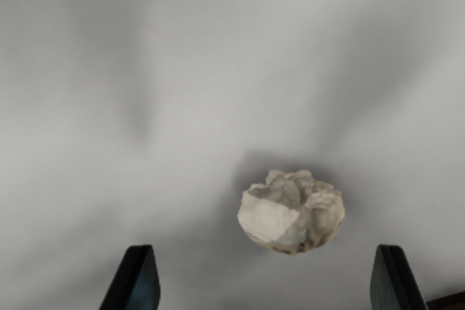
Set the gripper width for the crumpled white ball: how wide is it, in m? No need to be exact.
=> 0.04
